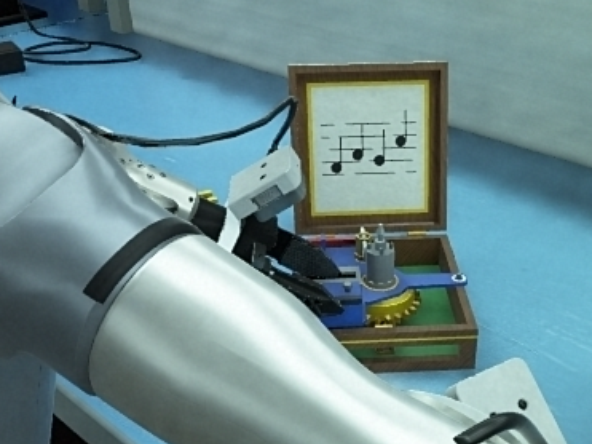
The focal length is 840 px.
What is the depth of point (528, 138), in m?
1.103
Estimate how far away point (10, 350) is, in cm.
29.1
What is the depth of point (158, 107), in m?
1.253
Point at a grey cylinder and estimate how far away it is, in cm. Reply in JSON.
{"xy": [378, 262], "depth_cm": 71.9}
